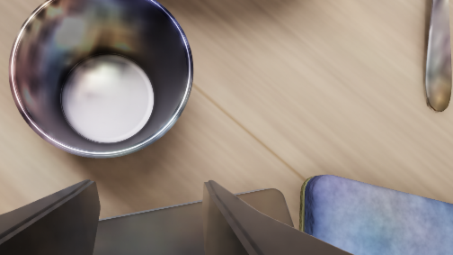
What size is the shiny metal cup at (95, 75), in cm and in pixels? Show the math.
Real span: about 7.2 cm
Endpoints: (37, 134), (164, 7)
Apparent span = sqrt((164 - 37)^2 + (134 - 7)^2) = 180 px
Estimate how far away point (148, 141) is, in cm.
15.9
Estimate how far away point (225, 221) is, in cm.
6.6
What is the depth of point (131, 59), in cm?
22.3
